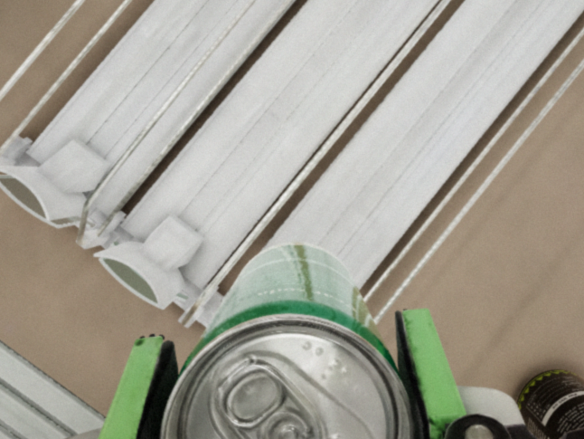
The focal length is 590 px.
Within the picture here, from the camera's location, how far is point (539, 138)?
38.4cm

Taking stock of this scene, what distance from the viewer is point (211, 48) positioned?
0.305 metres

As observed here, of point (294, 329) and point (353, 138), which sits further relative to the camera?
point (353, 138)

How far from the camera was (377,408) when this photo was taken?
0.124m

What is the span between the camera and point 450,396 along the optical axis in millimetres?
117

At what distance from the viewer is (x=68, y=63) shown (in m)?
0.390

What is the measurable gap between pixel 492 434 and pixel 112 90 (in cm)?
33.6

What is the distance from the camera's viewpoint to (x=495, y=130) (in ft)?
1.263

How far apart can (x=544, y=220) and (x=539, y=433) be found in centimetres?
13.6

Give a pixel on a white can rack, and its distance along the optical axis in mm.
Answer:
[64,157], 366 mm

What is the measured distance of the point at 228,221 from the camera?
0.385 meters

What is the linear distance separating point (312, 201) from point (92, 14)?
0.186 meters

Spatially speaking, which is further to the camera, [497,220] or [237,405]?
[497,220]

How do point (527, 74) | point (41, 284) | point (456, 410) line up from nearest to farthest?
point (456, 410) < point (527, 74) < point (41, 284)

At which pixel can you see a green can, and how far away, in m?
(321, 380), 0.123 m

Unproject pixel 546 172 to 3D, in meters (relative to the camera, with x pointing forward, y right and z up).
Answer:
(0.386, 0.174, 0.032)

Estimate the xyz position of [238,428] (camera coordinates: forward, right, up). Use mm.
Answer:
(123, -11, -42)

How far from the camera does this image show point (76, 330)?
1.323 feet

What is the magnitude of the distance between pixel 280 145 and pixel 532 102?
0.174 metres
